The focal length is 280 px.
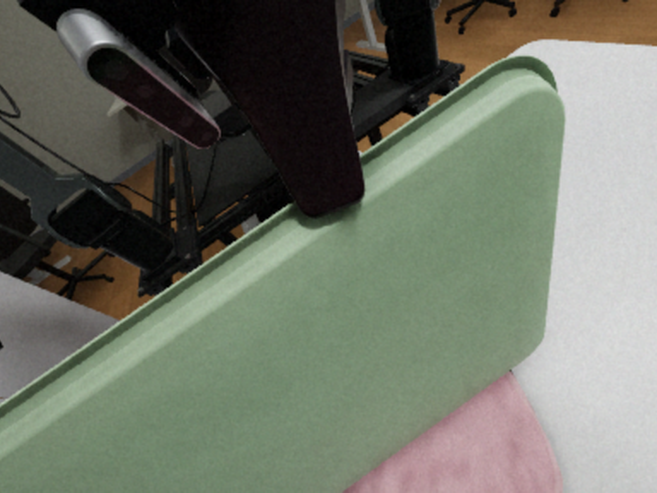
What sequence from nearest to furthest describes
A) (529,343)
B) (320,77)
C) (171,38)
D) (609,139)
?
1. (320,77)
2. (171,38)
3. (529,343)
4. (609,139)

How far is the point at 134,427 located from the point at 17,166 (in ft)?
1.514

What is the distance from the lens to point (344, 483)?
238mm

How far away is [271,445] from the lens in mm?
159

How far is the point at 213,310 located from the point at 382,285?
0.067m

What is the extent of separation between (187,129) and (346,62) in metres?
0.111

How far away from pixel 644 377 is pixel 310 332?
297mm

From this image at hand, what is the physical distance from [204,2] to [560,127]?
135 mm

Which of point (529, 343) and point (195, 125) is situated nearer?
point (195, 125)

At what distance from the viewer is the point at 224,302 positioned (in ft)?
0.317

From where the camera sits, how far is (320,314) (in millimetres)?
117

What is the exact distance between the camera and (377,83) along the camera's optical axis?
0.584 metres

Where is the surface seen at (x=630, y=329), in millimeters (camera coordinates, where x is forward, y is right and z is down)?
(243, 274, 75)

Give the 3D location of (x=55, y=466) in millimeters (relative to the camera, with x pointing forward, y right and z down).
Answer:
(108, -101, 81)

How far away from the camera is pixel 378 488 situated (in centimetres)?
24.4

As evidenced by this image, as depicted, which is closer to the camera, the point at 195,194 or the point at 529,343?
the point at 529,343

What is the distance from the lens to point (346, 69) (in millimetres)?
119

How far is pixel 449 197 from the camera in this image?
10.8 centimetres

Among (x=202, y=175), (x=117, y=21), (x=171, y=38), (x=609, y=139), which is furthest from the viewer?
(x=202, y=175)

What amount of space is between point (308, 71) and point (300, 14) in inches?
0.59

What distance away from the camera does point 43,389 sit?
10.2 centimetres

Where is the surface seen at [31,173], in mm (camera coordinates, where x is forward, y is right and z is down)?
(392, -396, -97)

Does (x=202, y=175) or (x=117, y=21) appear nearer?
(x=117, y=21)
